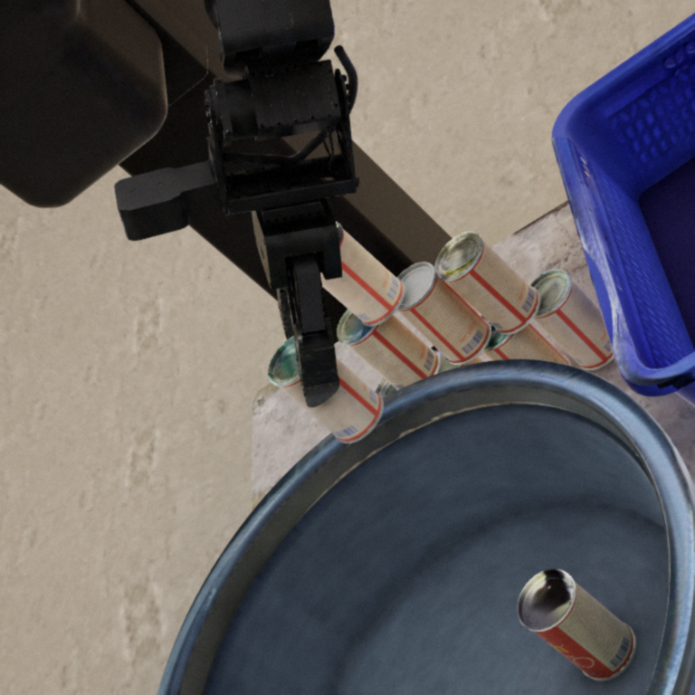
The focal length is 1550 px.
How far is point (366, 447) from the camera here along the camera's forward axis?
1341 millimetres

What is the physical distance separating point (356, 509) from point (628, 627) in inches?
10.89

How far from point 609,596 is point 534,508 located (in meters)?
0.134

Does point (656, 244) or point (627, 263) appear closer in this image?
point (627, 263)

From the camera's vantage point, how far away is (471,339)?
1.380 meters

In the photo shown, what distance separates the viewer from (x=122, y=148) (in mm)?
1425

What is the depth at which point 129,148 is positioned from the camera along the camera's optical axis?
1430mm

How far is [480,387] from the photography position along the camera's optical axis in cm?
126.7

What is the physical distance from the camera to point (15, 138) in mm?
1397

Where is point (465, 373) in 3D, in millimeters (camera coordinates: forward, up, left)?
(1280, -21, -97)

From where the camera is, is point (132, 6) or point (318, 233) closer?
point (318, 233)

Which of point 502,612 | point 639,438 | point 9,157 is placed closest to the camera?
point 639,438

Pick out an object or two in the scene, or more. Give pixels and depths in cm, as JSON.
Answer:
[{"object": "small can", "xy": [564, 607], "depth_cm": 114.6}]

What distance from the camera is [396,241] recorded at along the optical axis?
177.0 centimetres

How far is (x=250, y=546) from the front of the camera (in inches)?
53.16

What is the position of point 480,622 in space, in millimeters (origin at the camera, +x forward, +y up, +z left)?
(1314, -233, -113)

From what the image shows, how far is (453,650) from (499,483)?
0.147 metres

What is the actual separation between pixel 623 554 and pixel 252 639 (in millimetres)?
332
